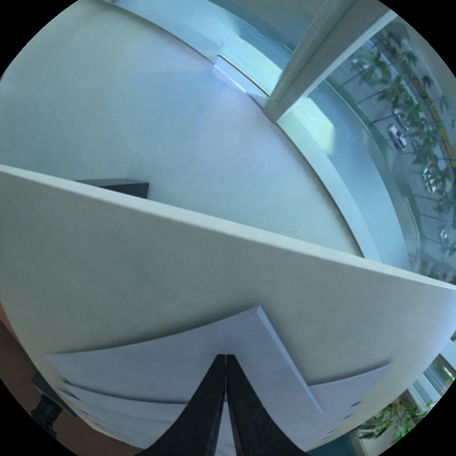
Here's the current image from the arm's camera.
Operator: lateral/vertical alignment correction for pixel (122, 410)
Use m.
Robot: In the wrist camera view, aligning the jaws with pixel (122, 410) takes a move of 0.124 metres to the left and 0.156 metres down.
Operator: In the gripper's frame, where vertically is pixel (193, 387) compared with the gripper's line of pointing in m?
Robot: Looking through the wrist camera, the vertical separation between the gripper's forward line and pixel (193, 387) is 0.050 metres down.
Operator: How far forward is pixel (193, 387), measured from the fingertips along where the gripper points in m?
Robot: The fingertips would come level with pixel (193, 387) after a forward move of 0.008 metres.
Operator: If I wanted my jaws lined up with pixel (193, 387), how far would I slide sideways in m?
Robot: Relative to the jaws, the side-to-side position of pixel (193, 387) is 0.023 metres to the left.
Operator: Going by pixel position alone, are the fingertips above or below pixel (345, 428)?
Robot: The fingertips appear above pixel (345, 428) in the photo.
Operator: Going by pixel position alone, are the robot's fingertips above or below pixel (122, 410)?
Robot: In the frame, the robot's fingertips are above pixel (122, 410).
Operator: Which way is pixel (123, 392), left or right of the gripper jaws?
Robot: Aligning the TCP with pixel (123, 392) requires a shift to the left.
